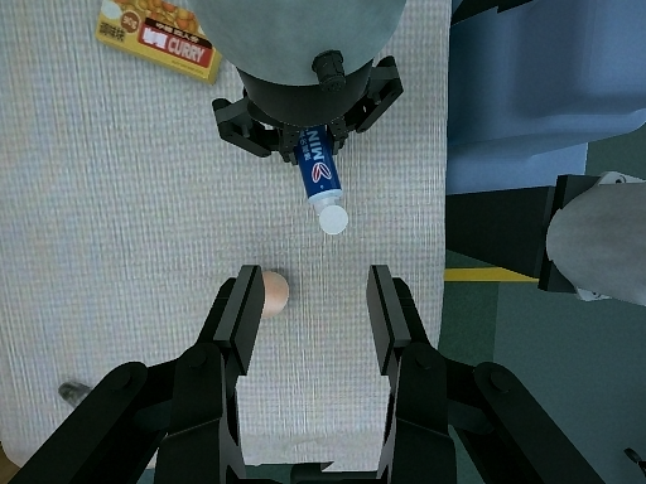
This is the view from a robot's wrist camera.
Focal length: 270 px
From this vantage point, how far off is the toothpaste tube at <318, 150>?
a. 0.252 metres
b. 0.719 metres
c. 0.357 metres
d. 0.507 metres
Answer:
a. 0.252 metres
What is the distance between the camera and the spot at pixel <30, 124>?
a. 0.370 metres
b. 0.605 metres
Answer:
a. 0.370 metres
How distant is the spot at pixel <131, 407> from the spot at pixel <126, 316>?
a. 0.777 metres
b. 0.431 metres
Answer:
b. 0.431 metres
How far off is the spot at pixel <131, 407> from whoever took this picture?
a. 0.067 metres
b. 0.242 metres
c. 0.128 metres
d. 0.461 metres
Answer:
a. 0.067 metres
